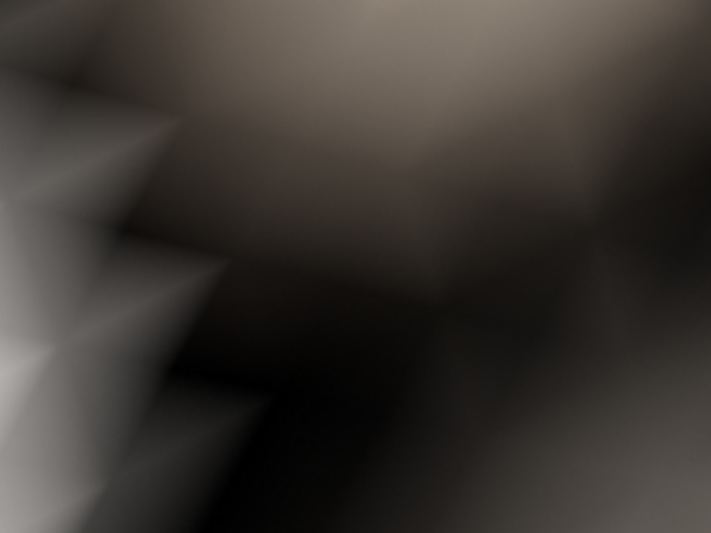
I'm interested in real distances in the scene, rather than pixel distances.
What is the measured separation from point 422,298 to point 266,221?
28mm

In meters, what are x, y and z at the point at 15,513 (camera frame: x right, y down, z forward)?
(-0.045, 0.033, 0.344)

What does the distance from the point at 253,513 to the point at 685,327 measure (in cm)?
7.5

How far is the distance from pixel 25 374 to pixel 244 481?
0.038 m

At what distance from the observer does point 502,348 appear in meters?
0.375

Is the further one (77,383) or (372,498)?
(372,498)

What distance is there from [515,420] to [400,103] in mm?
53

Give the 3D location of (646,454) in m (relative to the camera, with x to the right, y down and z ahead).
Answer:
(0.044, 0.028, 0.393)

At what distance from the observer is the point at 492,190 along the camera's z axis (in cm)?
36.8

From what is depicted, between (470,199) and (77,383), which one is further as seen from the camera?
(470,199)

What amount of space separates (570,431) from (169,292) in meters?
0.072

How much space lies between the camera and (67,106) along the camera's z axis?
13.13 inches

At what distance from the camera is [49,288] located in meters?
0.338

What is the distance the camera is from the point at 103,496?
35.0 centimetres

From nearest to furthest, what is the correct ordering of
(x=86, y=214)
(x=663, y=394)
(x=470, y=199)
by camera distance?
(x=86, y=214)
(x=470, y=199)
(x=663, y=394)

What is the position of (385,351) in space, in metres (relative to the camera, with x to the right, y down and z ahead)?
(0.004, 0.012, 0.366)

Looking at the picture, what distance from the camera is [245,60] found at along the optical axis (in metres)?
0.344

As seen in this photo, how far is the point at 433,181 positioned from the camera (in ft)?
1.191

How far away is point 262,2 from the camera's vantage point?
1.127ft

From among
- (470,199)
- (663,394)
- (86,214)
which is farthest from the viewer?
(663,394)

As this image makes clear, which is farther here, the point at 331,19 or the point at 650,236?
the point at 650,236

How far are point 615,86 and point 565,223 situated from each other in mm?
21

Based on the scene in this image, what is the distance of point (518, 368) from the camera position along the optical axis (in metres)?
0.378
